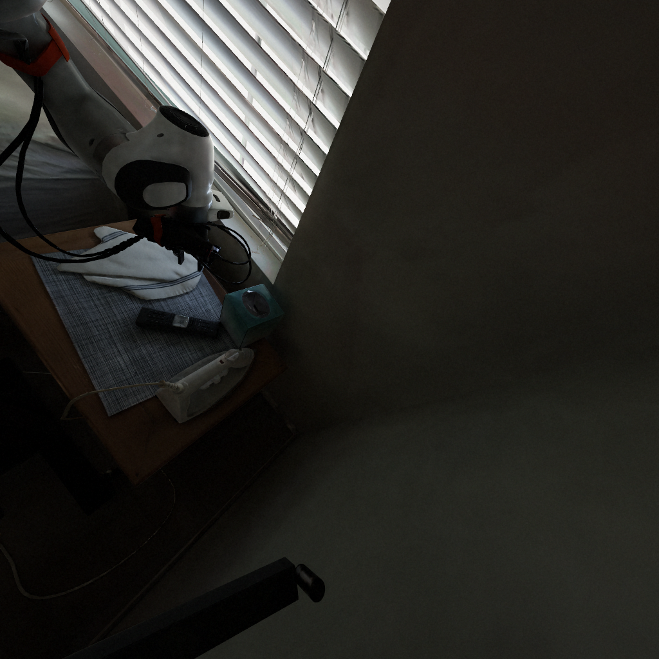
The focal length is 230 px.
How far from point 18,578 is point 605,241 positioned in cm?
156.1

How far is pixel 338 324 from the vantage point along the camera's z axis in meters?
0.59

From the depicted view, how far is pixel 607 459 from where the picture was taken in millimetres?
205

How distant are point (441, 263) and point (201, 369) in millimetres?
507

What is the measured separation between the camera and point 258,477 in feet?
3.37

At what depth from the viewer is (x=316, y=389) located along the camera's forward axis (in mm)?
843

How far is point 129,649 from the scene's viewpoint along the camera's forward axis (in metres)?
0.12

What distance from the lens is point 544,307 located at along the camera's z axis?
1.013 ft

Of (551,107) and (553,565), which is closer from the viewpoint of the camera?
(553,565)

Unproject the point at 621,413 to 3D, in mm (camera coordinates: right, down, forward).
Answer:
(283, 82, 227)

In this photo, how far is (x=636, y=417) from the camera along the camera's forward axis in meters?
0.22

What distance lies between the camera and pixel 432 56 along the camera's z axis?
0.867ft

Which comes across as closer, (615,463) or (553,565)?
(553,565)

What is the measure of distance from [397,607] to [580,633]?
0.14m

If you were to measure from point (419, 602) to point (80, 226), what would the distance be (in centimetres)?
132.7

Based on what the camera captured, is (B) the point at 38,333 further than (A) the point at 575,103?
Yes

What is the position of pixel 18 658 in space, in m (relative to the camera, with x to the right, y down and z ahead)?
(-0.871, 0.920, 0.656)

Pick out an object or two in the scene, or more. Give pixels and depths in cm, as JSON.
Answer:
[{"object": "dark grey remote control", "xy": [168, 322], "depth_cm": 60.8}, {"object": "teal tissue box", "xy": [262, 311], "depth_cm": 62.4}, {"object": "white clothes iron", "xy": [192, 400], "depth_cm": 52.1}]
